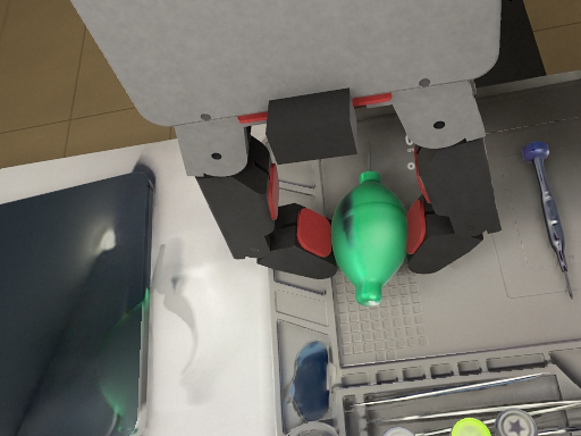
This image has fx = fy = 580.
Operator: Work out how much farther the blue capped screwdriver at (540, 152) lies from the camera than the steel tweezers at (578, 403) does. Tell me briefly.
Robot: That's about 8.1 centimeters.
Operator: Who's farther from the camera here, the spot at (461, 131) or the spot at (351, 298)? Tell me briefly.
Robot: The spot at (351, 298) is more distant.
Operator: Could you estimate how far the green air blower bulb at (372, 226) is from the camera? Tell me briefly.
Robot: Roughly 39.9 centimeters from the viewpoint.
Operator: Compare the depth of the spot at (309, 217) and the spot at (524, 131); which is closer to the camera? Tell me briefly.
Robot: The spot at (309, 217) sits closer.
